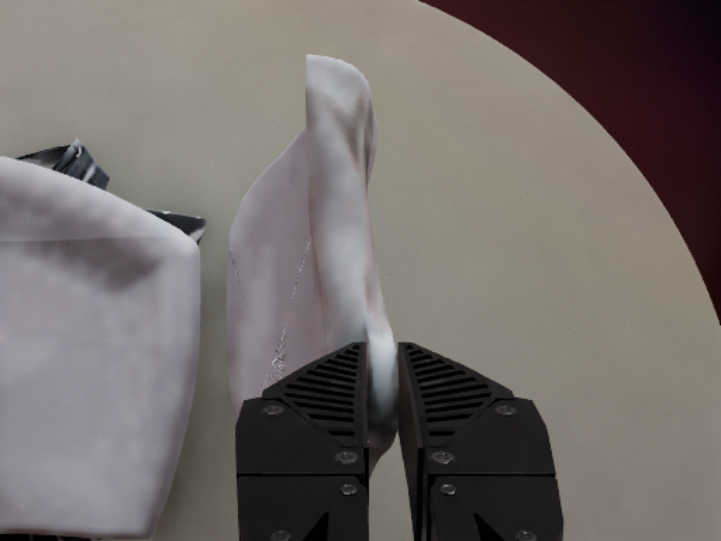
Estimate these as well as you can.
Between the spot at pixel 511,486 and the spot at pixel 368,238, which is further from where the shot was taken? Answer: the spot at pixel 368,238
How far back from the lens is the spot at pixel 706,116? Answer: about 56.2 inches
In this picture, how far from the camera is the spot at pixel 542,297? Answer: about 19.5 inches
Depth of the spot at pixel 385,165 from the viewer? Answer: about 18.6 inches
I need to know: is the spot at pixel 65,503 over 6.1 inches from the camera? Reply YES or NO. Answer: YES
Tell me the distance from the viewpoint to the spot at pixel 637,340. Answer: about 20.1 inches
